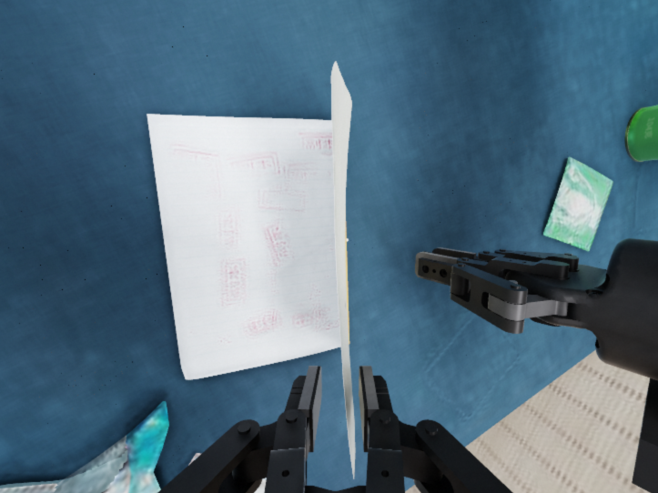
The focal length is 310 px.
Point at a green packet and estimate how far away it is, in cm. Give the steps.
Pixel: (577, 226)
Endpoints: (566, 242), (591, 168)
Apparent size = sqrt((591 - 566)^2 + (242 - 168)^2) = 78 px
Actual size: about 9.6 cm
Depth = focal length * actual size / apparent size = 310 * 9.6 / 78 = 38.2 cm
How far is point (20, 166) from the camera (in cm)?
20.5
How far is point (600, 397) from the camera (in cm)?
56.9
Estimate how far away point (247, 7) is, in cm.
23.6
